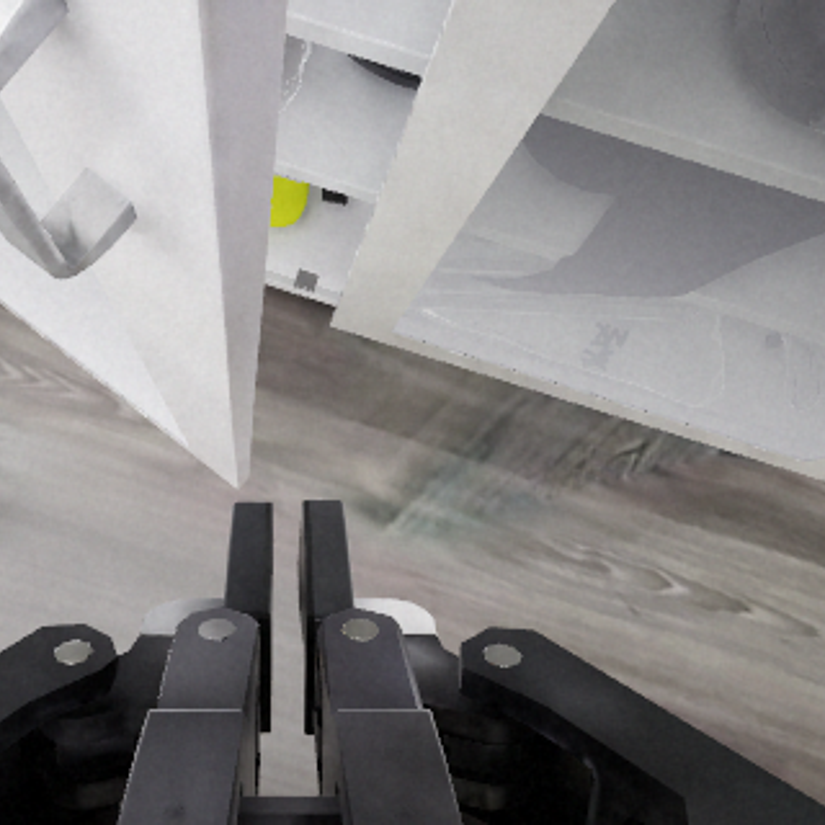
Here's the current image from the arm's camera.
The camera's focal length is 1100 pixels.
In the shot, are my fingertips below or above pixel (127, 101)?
below
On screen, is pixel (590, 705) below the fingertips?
yes
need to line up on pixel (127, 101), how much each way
left: 26 mm; up: 76 mm
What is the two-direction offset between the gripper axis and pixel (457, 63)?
right: 87 mm; up: 47 mm
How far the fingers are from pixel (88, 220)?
around 93 mm
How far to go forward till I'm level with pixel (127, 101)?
around 12 mm
